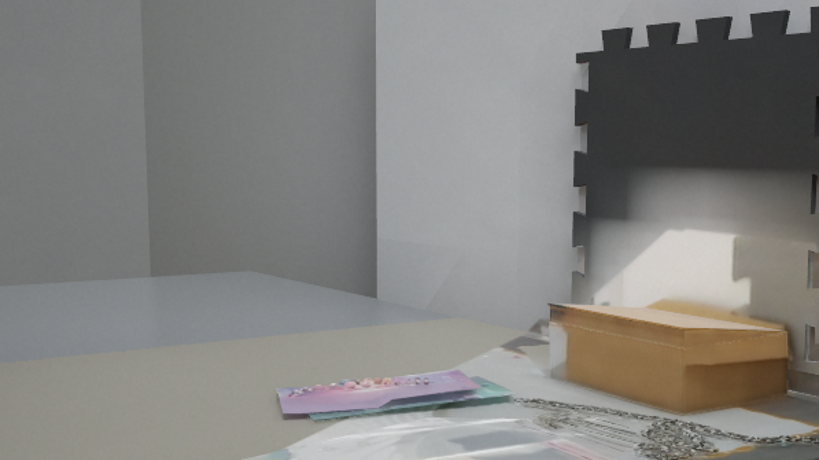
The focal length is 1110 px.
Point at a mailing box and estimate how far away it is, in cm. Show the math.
Pixel: (634, 364)
Endpoints: (548, 341), (787, 381)
Span in pixels = √((787 − 548)² + (381 − 341)²) = 242 px
Physical span ≈ 19.8 cm
Distance = focal length × physical span ÷ span in pixels = 1110 × 19.8 ÷ 242 = 90.8 cm
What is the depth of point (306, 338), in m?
1.143
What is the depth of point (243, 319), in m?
1.266
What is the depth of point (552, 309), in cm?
94.6
